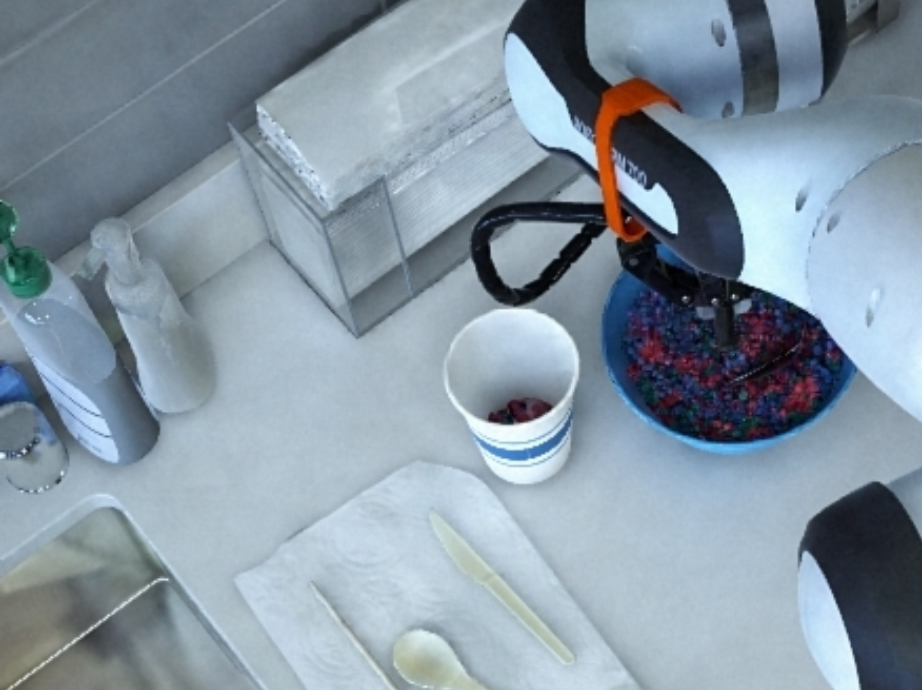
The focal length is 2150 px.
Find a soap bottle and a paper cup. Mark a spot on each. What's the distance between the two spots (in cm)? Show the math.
Soap bottle: at (123, 407), depth ≈ 143.4 cm
Paper cup: at (485, 356), depth ≈ 144.1 cm
Offset across the image ≈ 24.3 cm
Depth offset = 144.1 - 143.4 = 0.7 cm
Straight-line distance = √(offset across the image² + depth offset²) = √(24.3² + 0.7²) = 24.3 cm
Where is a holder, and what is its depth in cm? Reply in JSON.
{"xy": [876, 17], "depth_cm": 162.3}
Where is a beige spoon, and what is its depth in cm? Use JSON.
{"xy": [415, 657], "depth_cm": 141.8}
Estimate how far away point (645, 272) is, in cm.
134.9
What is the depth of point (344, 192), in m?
1.416
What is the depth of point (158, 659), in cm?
162.2
